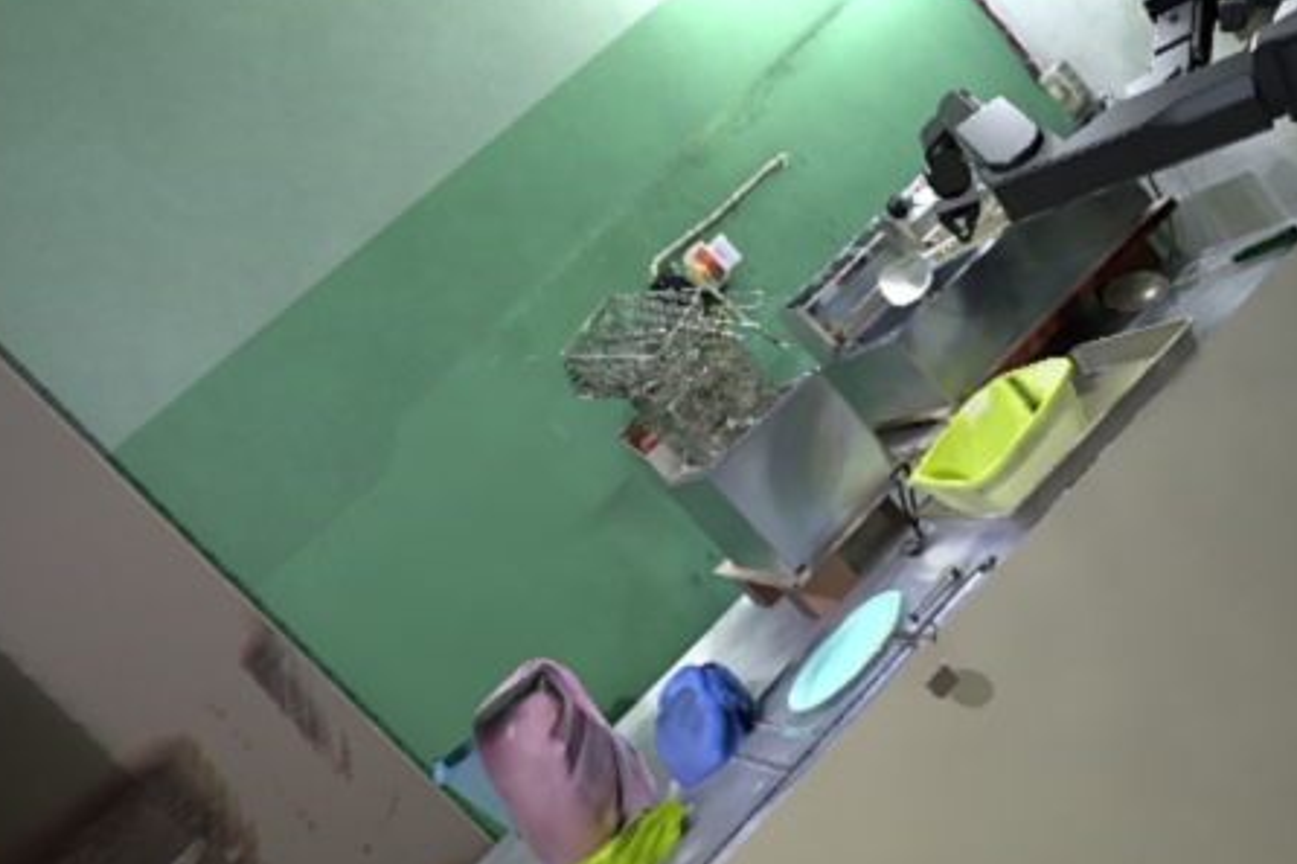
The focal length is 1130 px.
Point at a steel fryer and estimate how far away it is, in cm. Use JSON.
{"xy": [751, 519], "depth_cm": 184.8}
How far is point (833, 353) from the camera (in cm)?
223.4
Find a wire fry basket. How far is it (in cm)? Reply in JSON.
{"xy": [673, 370], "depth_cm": 195.9}
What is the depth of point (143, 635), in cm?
212.7
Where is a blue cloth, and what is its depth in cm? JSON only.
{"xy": [708, 699], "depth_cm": 176.2}
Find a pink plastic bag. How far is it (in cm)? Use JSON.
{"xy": [545, 714], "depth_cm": 164.9}
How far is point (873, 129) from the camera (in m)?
2.629
